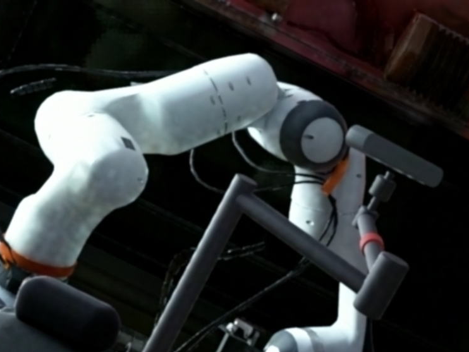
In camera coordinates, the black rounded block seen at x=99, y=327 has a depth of 6 ft.
